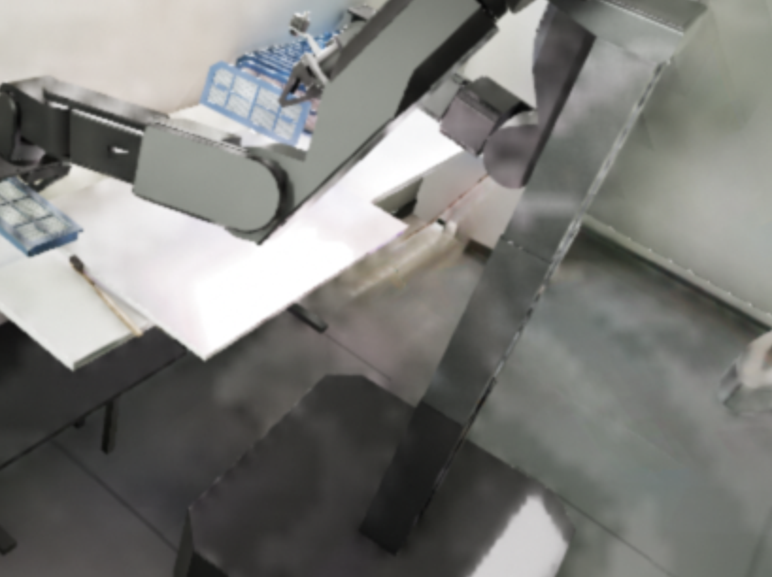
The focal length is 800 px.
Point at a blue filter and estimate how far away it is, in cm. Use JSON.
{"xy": [250, 106], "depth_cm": 143.3}
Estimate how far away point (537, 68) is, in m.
1.16
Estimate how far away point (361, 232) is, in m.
1.32
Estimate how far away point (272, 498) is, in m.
1.48
